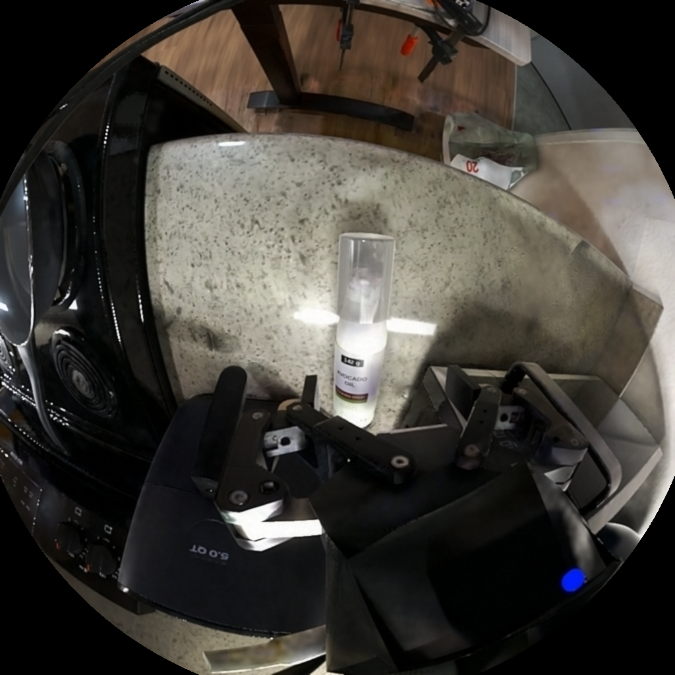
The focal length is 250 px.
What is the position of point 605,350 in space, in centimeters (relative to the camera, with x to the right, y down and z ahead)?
(60.6, 2.9, 33.4)

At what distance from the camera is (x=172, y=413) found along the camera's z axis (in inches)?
13.18

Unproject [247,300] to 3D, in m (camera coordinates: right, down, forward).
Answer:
(-0.100, -0.041, 0.265)

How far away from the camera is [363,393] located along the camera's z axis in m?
0.268

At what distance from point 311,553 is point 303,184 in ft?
1.155

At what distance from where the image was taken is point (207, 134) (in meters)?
0.270

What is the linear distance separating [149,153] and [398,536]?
1.144 ft

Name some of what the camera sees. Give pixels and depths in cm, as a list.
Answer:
- cooking oil bottle (356, 300): 21.8 cm

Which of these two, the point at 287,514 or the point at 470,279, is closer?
the point at 287,514

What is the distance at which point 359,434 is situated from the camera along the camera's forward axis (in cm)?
8.5

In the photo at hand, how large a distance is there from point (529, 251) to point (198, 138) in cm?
40.6

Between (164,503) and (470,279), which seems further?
(470,279)

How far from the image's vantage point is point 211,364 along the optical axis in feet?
1.001

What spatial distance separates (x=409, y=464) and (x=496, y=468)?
34 mm

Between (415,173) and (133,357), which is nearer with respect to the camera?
(415,173)

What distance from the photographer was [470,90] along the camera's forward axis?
0.649 metres

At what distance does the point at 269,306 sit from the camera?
27.0 centimetres

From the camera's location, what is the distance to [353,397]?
0.271m
